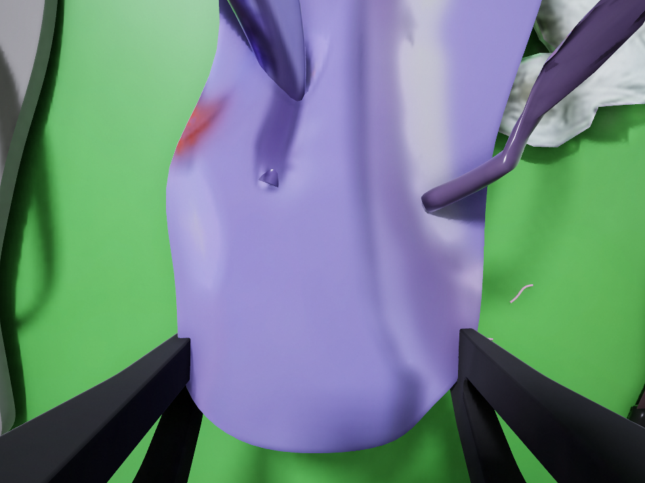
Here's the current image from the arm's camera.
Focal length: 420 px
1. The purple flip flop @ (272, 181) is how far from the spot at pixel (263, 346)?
38 millimeters
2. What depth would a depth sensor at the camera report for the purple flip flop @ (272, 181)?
91 millimeters
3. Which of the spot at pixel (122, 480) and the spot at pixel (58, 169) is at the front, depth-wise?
the spot at pixel (58, 169)
